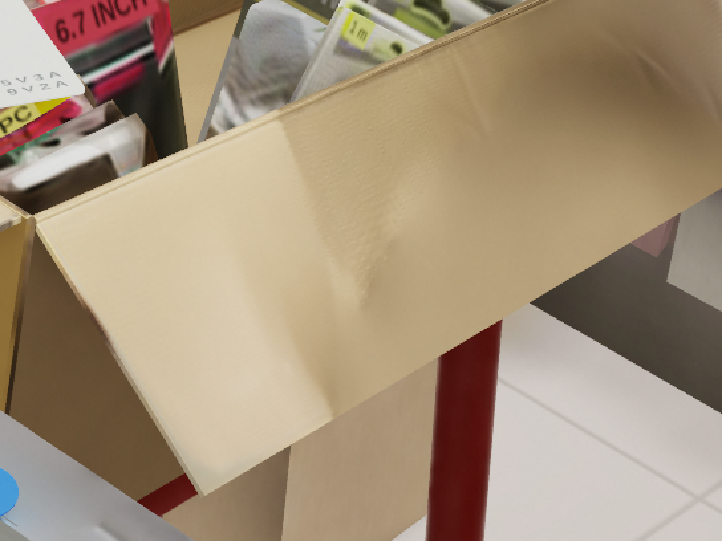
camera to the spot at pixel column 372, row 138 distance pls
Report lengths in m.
Roughly 1.52 m.
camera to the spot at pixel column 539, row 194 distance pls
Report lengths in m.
Roughly 1.58 m.
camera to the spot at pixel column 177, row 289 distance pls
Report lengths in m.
Roughly 1.42 m.
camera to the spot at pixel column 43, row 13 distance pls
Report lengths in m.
Roughly 1.60 m.
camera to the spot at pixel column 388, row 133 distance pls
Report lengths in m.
Roughly 1.52 m.
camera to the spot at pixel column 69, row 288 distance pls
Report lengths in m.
Roughly 1.43 m.
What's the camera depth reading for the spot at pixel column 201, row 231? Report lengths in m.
That's 1.44 m.
